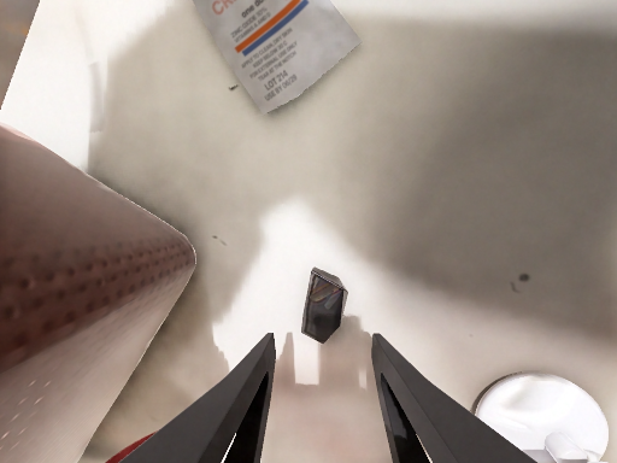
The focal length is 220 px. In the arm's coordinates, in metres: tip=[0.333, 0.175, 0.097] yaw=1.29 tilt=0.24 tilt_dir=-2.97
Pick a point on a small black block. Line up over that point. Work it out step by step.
Small black block: at (323, 283)
Going straight down, the gripper lands at: (326, 315)
Gap right in the image ≈ -0.001 m
Gap up in the image ≈ 0.018 m
Image right, in the arm's axes = (cos(yaw), sin(yaw)) = (cos(1.29), sin(1.29)) = (0.277, 0.961)
Image up, in the arm's axes = (-sin(yaw), cos(yaw)) = (-0.961, 0.277)
Move = gap right × image right + gap up × image up = -0.001 × (0.277, 0.961) + 0.018 × (-0.961, 0.277) = (-0.018, 0.004) m
Goal = tip + move = (0.333, 0.175) + (-0.018, 0.004) = (0.315, 0.179) m
Distance to move = √((-0.018)² + 0.004²) = 0.018 m
Already lined up (within 0.02 m)? 0.018 < 0.02, so yes
